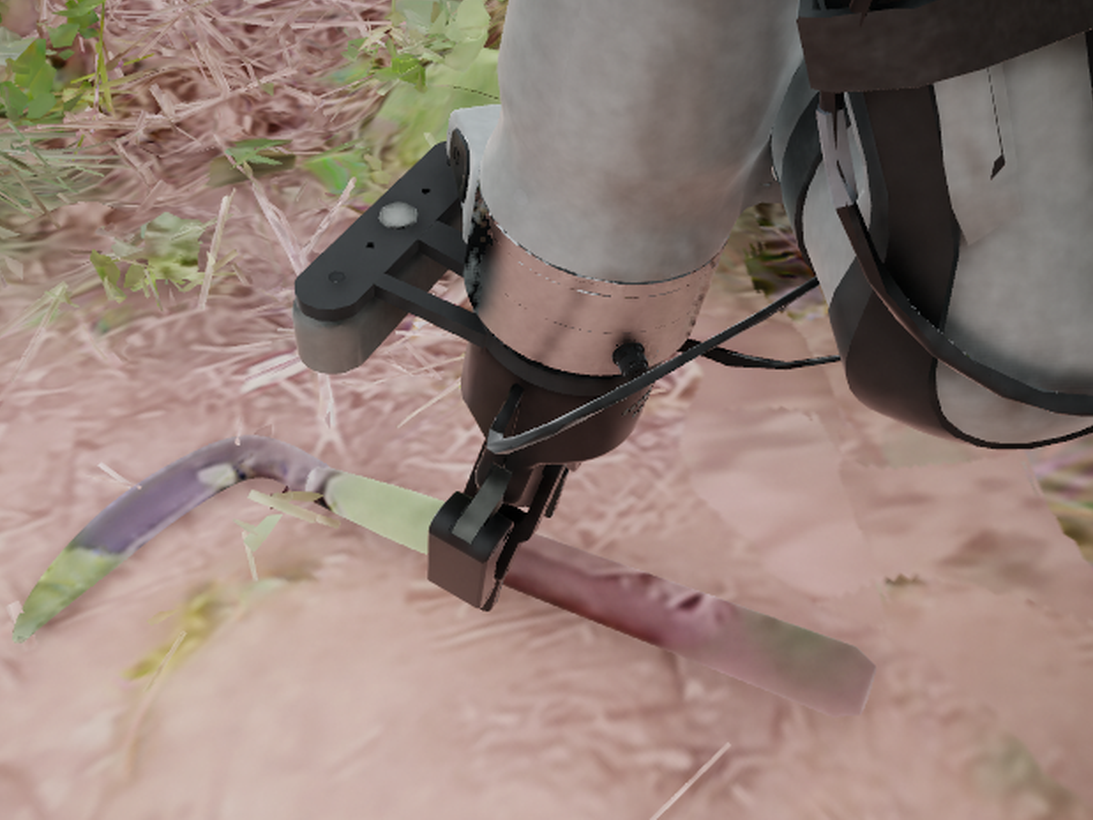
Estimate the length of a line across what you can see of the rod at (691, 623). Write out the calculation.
Physical size ≈ 3.0 cm
Edge pixels: (679, 655), (704, 593)
Size in the image = √((704 - 679)² + (655 - 593)²) = 67 px
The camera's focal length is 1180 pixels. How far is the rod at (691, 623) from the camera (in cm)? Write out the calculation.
Depth = focal length × physical size / size in the image = 1180 × 3.0 / 67 = 52.8 cm
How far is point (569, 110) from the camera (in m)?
0.33
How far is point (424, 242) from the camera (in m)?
0.45
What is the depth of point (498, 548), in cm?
46.9
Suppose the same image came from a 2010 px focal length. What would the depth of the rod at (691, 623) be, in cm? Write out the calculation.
Depth = focal length × physical size / size in the image = 2010 × 3.0 / 67 = 90.0 cm
